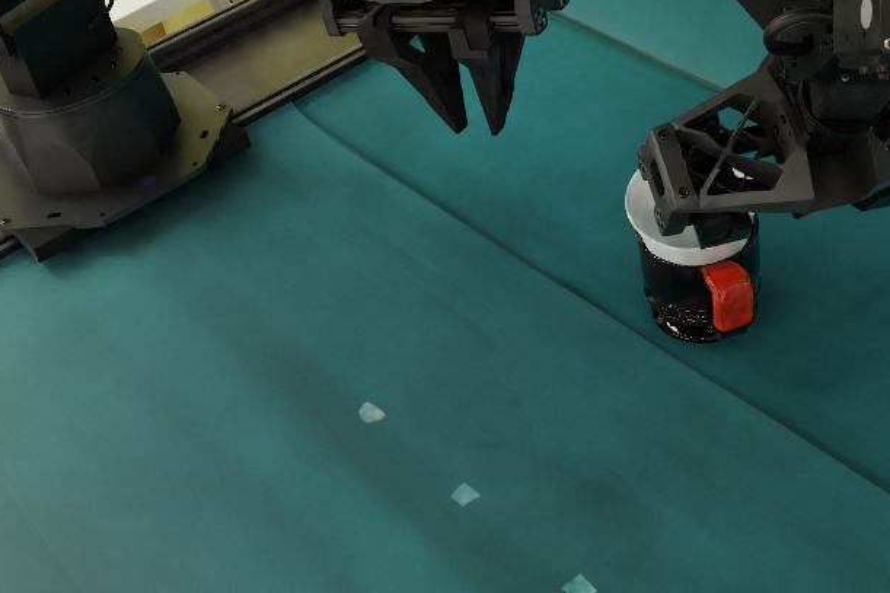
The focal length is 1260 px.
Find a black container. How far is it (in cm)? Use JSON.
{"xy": [691, 312], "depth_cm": 75.2}
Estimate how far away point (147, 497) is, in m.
0.744
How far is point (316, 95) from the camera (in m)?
1.078
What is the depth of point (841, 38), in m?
0.428
